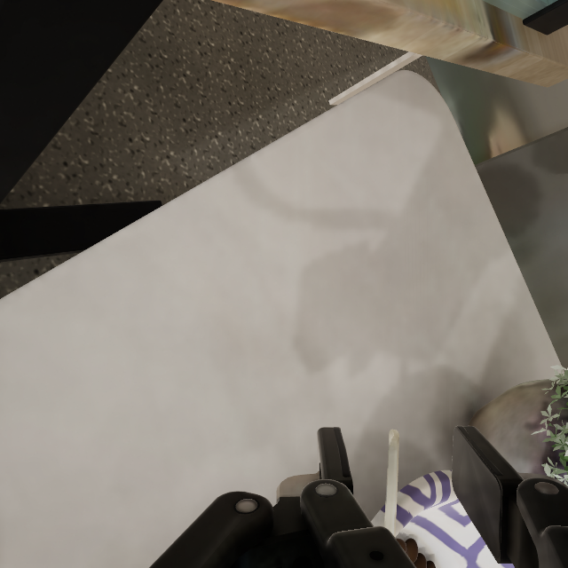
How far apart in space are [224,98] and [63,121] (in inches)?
32.26

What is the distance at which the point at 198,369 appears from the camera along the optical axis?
17.1 cm

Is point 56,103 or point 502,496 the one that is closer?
point 502,496

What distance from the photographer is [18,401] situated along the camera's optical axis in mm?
134

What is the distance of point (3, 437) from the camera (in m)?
0.130

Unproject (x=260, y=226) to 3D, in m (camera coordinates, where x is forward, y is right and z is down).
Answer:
(0.200, -0.009, -0.023)

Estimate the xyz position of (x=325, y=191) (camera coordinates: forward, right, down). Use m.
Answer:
(0.229, 0.019, -0.042)

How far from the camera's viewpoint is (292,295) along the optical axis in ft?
0.673

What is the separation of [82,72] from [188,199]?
211 mm

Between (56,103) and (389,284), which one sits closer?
(389,284)

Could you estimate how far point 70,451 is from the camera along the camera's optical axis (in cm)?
14.1

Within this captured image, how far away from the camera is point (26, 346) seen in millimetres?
137

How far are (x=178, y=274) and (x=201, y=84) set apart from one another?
1.057m

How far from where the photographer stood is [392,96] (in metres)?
0.278

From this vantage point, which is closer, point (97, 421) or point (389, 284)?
point (97, 421)

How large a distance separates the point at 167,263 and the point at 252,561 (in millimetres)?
98

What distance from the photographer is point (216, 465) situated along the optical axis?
170 mm
